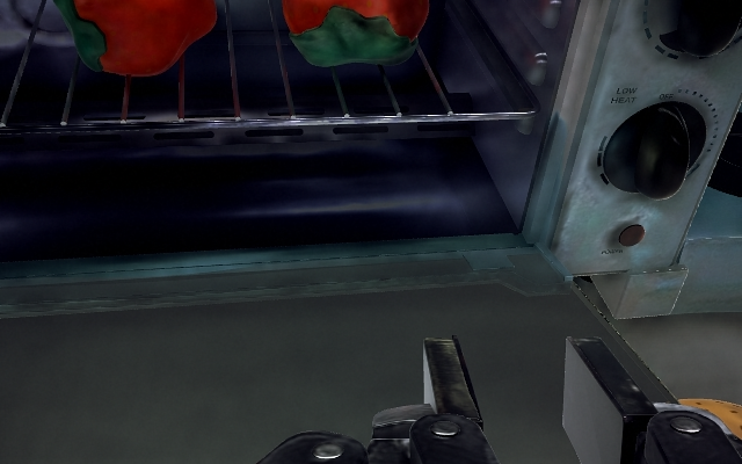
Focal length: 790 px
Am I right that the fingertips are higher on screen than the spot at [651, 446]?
Yes.
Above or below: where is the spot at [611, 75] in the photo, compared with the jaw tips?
Above.
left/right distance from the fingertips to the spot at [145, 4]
Left: 10.0 centimeters.
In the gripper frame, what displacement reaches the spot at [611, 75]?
Right: 5.0 centimeters, up: 5.8 centimeters and forward: 10.3 centimeters.
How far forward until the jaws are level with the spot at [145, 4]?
11.1 centimeters.
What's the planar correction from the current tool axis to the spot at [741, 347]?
Right: 12.7 centimeters and down: 5.6 centimeters.
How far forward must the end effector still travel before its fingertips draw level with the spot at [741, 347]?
14.6 centimeters.
